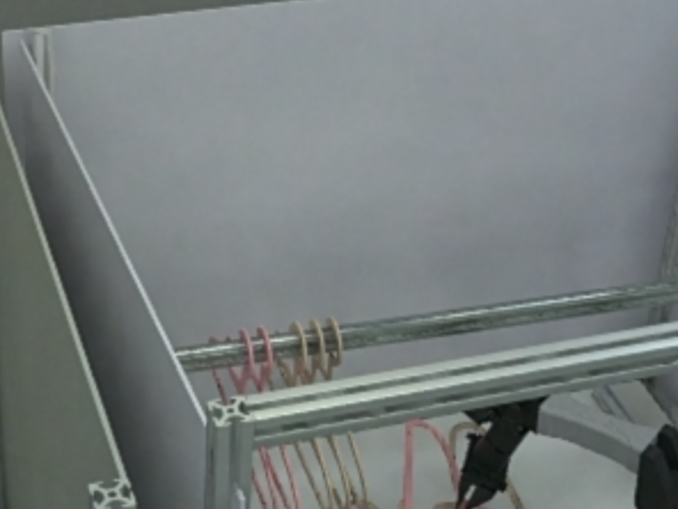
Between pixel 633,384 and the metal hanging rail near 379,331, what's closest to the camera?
The metal hanging rail near 379,331
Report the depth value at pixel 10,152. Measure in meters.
2.17 metres
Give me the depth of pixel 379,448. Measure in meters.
3.10 metres
